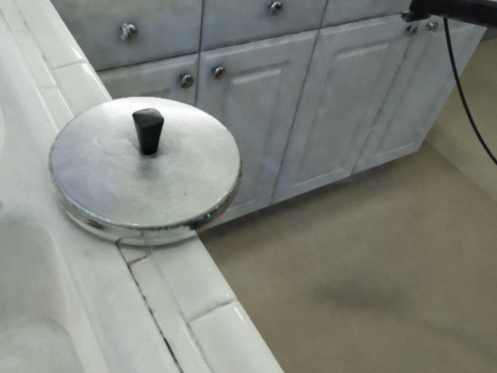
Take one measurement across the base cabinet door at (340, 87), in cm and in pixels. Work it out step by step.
Actual span: about 60.1 cm
Edge pixels: (288, 198), (374, 17)
Span in pixels = sqrt((374 - 288)^2 + (198 - 17)^2) = 200 px
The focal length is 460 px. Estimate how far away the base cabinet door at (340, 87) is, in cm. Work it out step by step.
Distance from the camera = focal length * actual span / span in pixels = 460 * 60.1 / 200 = 138.2 cm
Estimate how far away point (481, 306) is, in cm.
146.4
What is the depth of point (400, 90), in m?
1.417
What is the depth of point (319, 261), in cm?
150.0
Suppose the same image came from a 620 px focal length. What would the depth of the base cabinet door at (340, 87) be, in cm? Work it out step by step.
Distance from the camera = focal length * actual span / span in pixels = 620 * 60.1 / 200 = 186.3 cm
